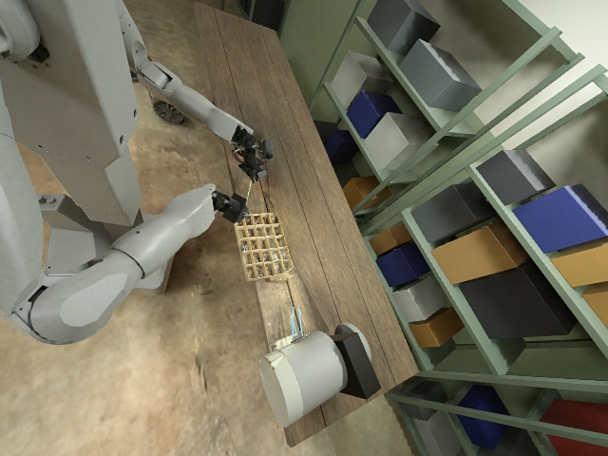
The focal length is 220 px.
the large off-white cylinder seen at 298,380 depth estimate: 65 centimeters.
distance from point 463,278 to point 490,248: 22 centimeters.
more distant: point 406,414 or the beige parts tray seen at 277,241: Point 406,414.
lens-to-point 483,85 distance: 136 centimeters.
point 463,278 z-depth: 124 centimeters.
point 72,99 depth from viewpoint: 49 centimeters.
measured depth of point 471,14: 136 centimeters.
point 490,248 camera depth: 112 centimeters.
